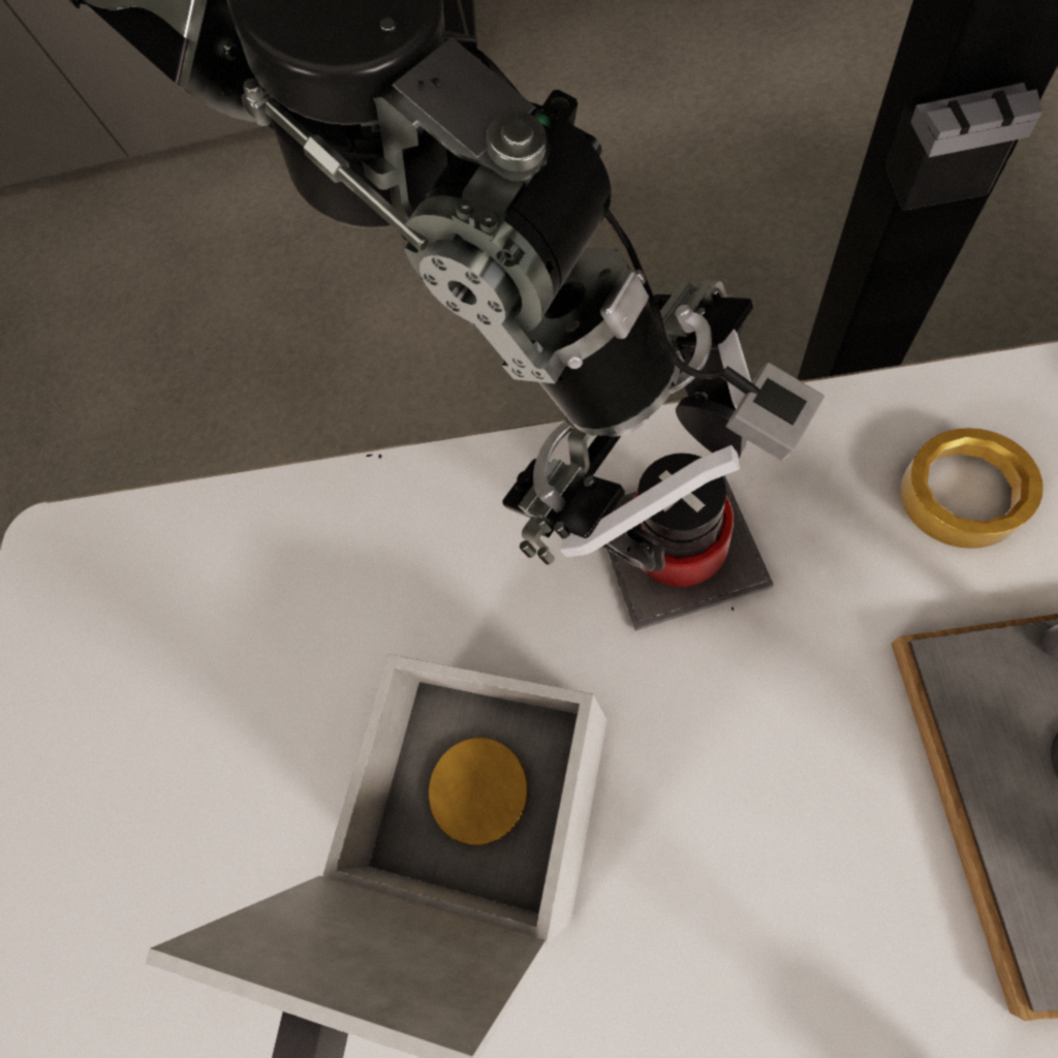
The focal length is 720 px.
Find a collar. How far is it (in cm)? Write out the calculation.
Location: (992, 445)
Endpoints: (925, 532), (1015, 442)
Size in the image = √((1015 − 925)² + (532 − 442)²) = 127 px
True size ≈ 7.5 cm
Distance = focal length × true size / size in the image = 720 × 7.5 / 127 = 42.5 cm
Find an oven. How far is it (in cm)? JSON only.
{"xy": [365, 939], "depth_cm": 27.6}
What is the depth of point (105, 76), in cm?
168.7
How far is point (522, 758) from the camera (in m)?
0.391
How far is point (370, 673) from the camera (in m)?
0.475
